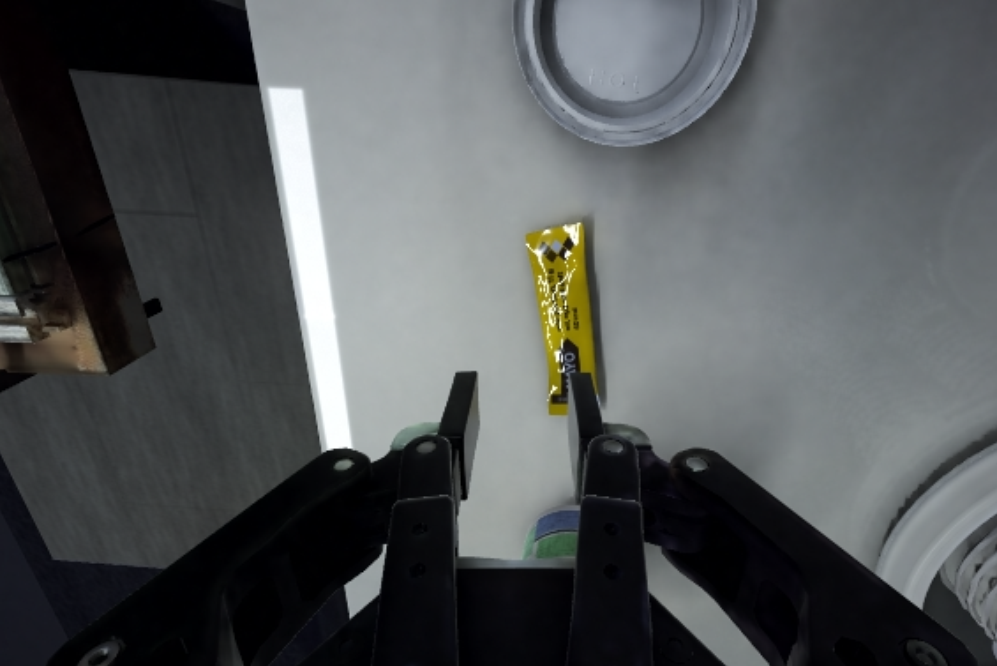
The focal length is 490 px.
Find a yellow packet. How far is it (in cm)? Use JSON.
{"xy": [563, 260], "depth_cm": 24.6}
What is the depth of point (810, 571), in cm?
8.5
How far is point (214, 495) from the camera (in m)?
1.49
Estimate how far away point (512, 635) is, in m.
0.08
